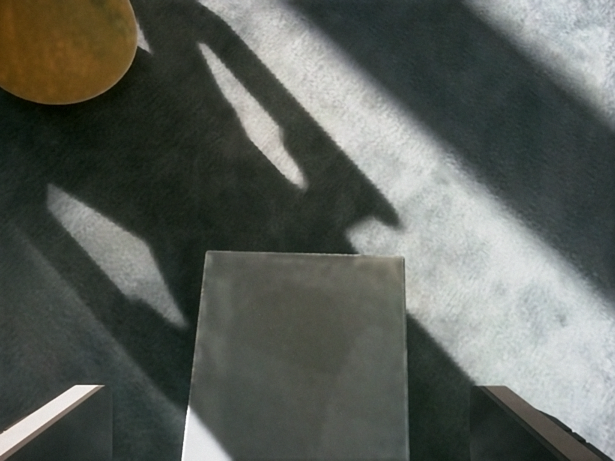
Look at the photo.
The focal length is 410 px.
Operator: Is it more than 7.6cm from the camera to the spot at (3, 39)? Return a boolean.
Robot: true
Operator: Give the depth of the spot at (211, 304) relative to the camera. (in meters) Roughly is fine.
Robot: about 0.13m
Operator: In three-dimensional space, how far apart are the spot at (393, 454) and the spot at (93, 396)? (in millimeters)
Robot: about 84mm
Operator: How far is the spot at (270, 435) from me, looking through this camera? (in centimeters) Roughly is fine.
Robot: about 12cm
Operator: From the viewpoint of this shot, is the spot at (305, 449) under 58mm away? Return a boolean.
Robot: false
